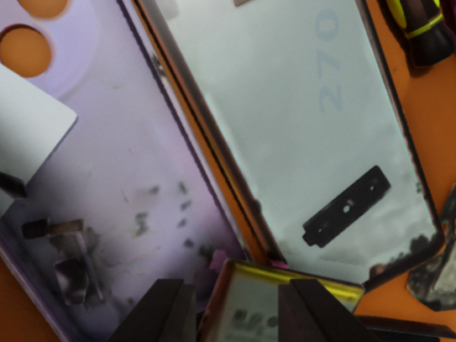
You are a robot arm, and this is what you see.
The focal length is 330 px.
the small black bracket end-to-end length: 1.8 inches
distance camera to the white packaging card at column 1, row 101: 4.7 inches
